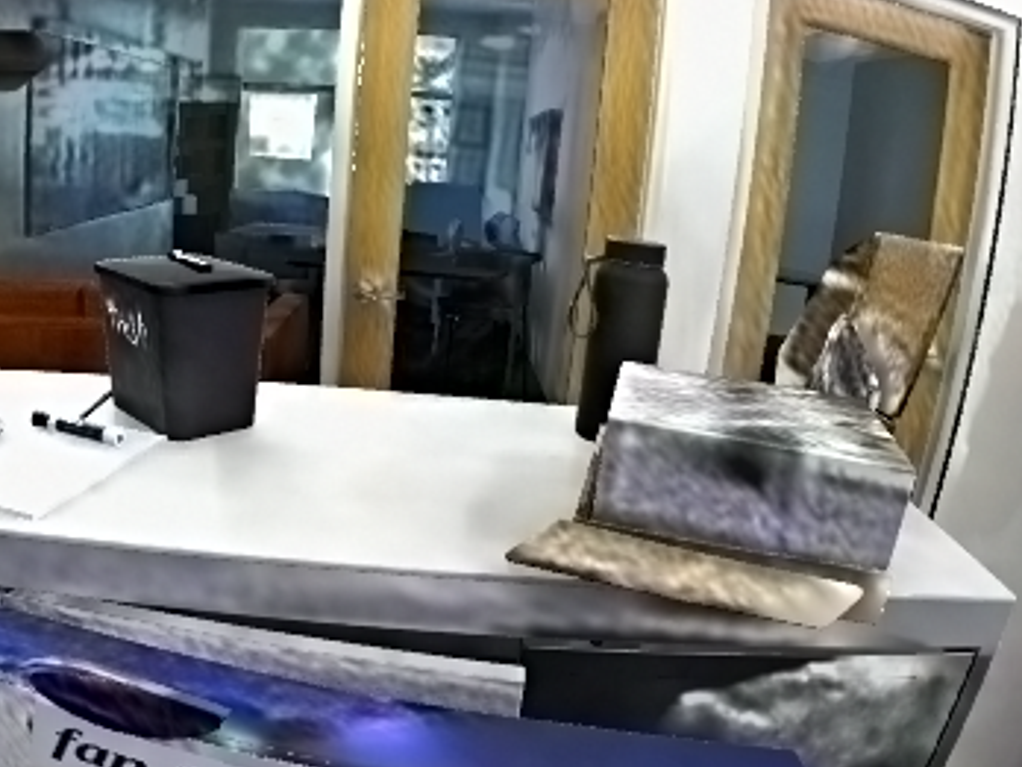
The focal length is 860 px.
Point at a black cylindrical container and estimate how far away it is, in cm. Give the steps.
Position in the image: (618, 327)
Edge pixels: (573, 334), (660, 346)
Size in pixels = sqrt((660 - 573)^2 + (346 - 334)^2) = 88 px
Physical size ≈ 9.7 cm
Depth = focal length * physical size / size in pixels = 860 * 9.7 / 88 = 94.8 cm
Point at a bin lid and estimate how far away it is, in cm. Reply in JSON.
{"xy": [154, 274], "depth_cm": 81.8}
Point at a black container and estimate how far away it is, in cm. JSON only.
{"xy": [215, 351], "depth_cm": 83.6}
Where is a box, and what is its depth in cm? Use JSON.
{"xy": [703, 433], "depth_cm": 59.4}
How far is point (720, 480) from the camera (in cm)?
60.1
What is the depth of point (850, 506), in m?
0.579
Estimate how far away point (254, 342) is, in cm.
86.6
